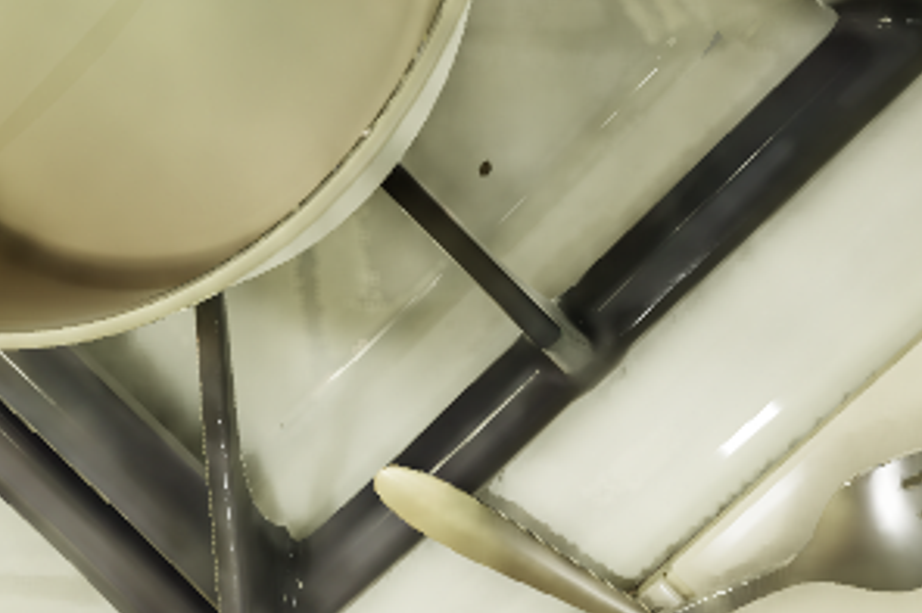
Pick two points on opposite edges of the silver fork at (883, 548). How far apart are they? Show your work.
Actual size ≈ 2.8 cm
Edge pixels: (846, 482), (908, 590)
Size in pixels = √((908 - 846)² + (590 - 482)²) = 125 px
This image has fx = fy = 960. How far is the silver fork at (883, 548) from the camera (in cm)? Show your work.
Depth = focal length × actual size / size in pixels = 960 × 2.8 / 125 = 21.5 cm
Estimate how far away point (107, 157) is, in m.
0.207
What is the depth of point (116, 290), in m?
0.203
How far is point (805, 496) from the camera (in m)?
0.229
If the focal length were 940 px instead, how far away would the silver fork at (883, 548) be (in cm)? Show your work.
Depth = focal length × actual size / size in pixels = 940 × 2.8 / 125 = 21.1 cm
